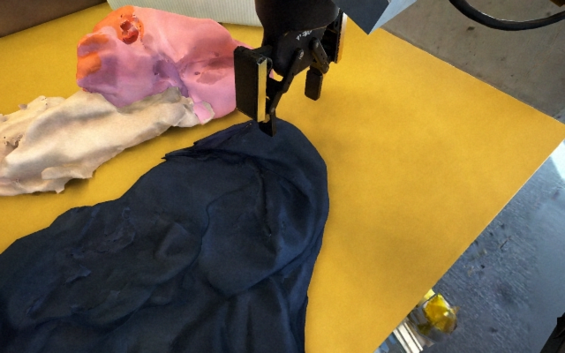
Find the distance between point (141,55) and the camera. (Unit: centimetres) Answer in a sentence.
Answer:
Point (141,55) sits about 29.3 centimetres away.
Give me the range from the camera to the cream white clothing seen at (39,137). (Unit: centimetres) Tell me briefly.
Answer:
Roughly 26.6 centimetres.
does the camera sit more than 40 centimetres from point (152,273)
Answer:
nope
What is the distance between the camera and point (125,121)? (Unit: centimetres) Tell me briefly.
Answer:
Looks like 30.2 centimetres.
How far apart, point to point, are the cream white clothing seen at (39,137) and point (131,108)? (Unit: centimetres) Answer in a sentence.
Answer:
I get 10.4 centimetres.
